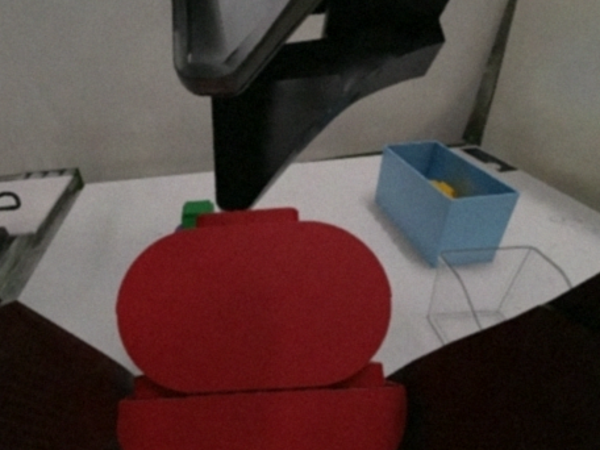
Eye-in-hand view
To fit around the red toy brick at (x=271, y=287), the fingers should spread 42 mm.
In real life, the red toy brick at (x=271, y=287) is about 63 mm long.
As for the red toy brick at (x=271, y=287) and the blue container at (x=423, y=229), the farther away is the blue container.
